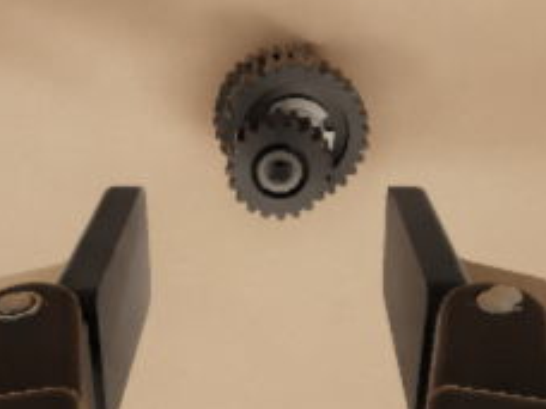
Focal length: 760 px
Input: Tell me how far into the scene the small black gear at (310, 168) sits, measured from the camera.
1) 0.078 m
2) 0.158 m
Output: 2) 0.158 m
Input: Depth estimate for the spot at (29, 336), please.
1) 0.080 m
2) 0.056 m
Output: 1) 0.080 m
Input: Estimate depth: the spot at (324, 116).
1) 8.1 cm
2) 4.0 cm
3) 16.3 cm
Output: 3) 16.3 cm
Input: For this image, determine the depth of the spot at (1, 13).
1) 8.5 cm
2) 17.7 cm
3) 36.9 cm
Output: 2) 17.7 cm
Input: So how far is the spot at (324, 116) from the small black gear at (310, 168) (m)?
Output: 0.013 m.
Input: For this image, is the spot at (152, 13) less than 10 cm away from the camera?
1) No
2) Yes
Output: 1) No
